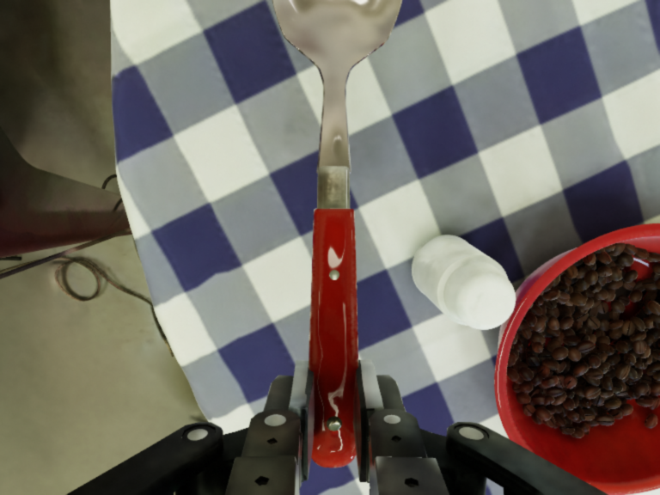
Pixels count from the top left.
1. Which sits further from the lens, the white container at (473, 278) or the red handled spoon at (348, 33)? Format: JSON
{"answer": "white container"}
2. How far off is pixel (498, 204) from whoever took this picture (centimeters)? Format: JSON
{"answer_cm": 27.8}
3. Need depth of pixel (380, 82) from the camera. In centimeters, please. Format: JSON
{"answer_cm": 26.0}
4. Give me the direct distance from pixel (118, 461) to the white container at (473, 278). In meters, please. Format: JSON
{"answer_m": 1.221}
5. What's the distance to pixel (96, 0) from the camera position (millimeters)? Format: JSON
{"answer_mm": 910}
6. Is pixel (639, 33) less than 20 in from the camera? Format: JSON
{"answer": true}
